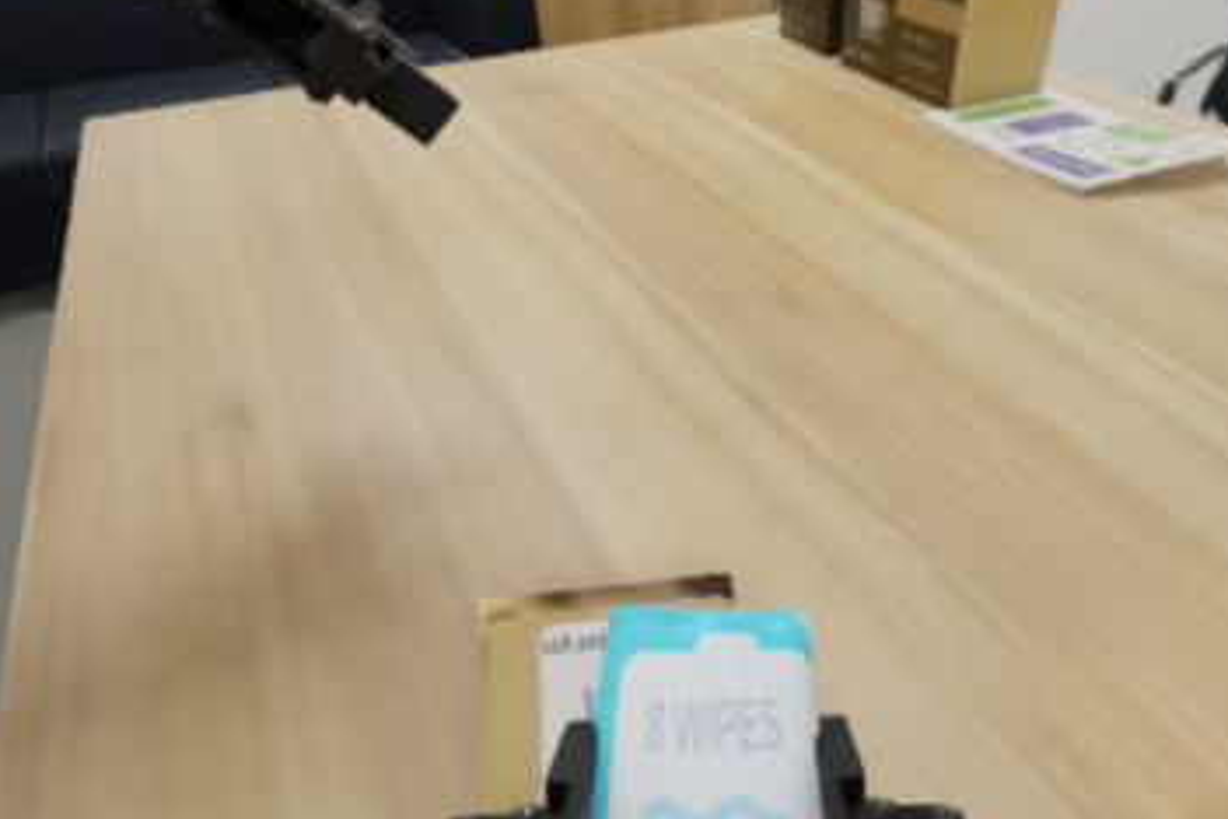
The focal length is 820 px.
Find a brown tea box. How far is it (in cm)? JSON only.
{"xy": [914, 47], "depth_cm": 65.9}
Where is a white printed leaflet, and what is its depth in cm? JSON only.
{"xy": [1065, 145], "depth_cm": 58.5}
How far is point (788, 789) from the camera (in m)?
0.147
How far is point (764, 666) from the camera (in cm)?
16.8
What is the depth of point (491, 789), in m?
0.191
